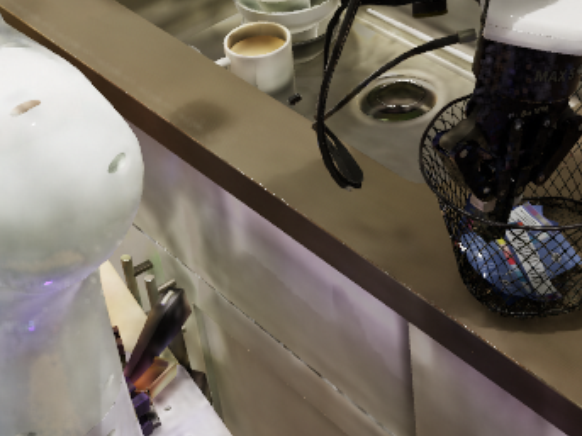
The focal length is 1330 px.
Looking at this photo, what's the depth of the spot at pixel 138,68? Measure in m. Number only.

1.36

Looking at this photo, what's the depth of the spot at pixel 306,379? Measure in m. Number only.

1.32

Looking at this photo, what's the depth of the spot at pixel 396,384? Measure in m. Number only.

1.18

Looking at this photo, what's the depth of the spot at pixel 486,29? Measure in m. Number only.

0.84

Looking at this photo, what's the depth of the spot at pixel 333,306? Measure in m. Number only.

1.20

Looking at this photo, what's the depth of the spot at pixel 238,119? Measure in m. Number only.

1.27

Estimate the distance from the camera to the spot at pixel 162,83. Measure in m. Number only.

1.33

